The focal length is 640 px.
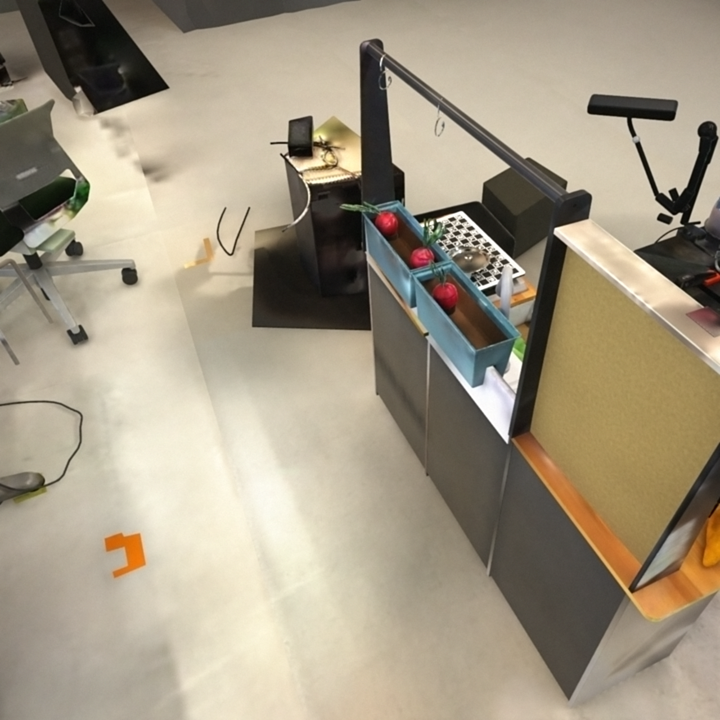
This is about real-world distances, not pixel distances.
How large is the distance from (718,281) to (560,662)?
33.77 inches

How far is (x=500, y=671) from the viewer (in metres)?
1.460

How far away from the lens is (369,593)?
160.7 centimetres

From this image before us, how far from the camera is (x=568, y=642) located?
1289mm

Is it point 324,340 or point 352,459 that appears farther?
point 324,340

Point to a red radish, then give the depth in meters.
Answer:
[446, 292], 1.276 meters

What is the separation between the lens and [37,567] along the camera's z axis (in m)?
1.713

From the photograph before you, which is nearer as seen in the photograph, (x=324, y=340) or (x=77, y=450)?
(x=77, y=450)

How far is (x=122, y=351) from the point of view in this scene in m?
2.292

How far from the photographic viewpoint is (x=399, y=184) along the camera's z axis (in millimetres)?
2134

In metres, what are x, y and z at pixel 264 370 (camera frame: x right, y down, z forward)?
(-0.327, 0.037, 2.181)

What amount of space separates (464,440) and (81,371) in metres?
1.444

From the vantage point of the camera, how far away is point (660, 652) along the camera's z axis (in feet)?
4.576

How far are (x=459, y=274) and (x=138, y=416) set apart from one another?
1.241 m

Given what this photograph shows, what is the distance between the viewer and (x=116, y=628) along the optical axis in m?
1.583

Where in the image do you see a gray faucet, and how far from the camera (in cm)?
(505,295), 121.1 cm

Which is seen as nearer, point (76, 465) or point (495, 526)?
point (495, 526)

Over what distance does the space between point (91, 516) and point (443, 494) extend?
39.19 inches

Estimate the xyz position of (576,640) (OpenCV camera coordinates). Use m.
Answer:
(0.424, 0.551, 1.252)
